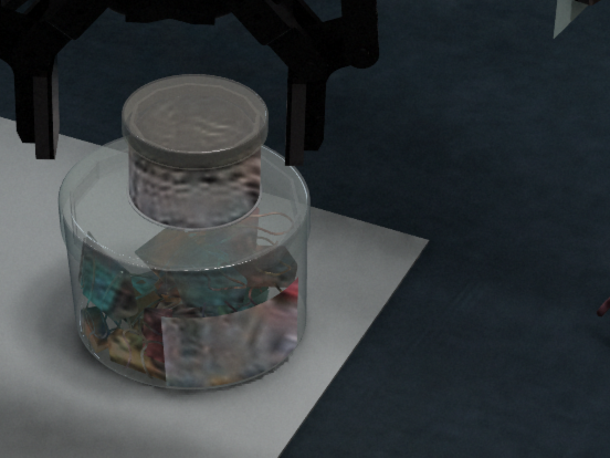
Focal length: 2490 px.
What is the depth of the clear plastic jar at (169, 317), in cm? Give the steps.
Actual size ~ 9.5 cm
Opposite edges: (75, 319), (305, 315)
Size in pixels = sqrt((305 - 75)**2 + (319 - 315)**2) = 230 px
Depth = focal length * actual size / size in pixels = 2490 * 9.5 / 230 = 102.8 cm
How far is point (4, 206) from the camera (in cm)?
111.3
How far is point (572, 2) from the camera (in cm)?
99.4
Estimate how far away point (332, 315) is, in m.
1.056
